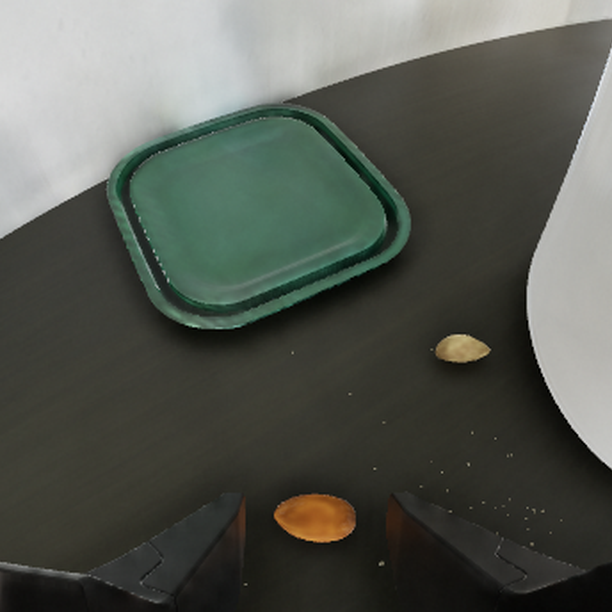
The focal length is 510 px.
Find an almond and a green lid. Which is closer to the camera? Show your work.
Almond: pixel (328, 516), depth ≈ 11.8 cm
Green lid: pixel (253, 249), depth ≈ 15.7 cm
Comparison: 11.8 < 15.7
Closer: almond
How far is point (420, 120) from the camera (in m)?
0.193
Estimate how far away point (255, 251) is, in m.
0.157
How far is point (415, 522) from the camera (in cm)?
8.7
